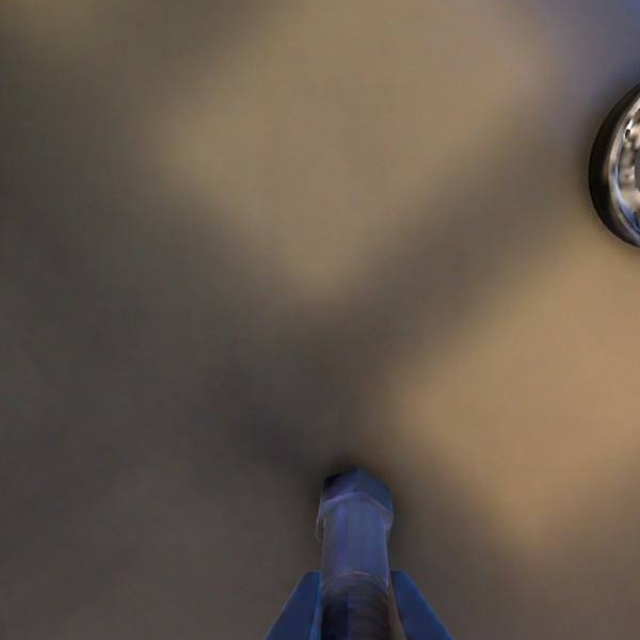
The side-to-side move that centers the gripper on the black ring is 5.3 cm to the right.
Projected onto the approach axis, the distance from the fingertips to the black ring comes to 2.8 cm.
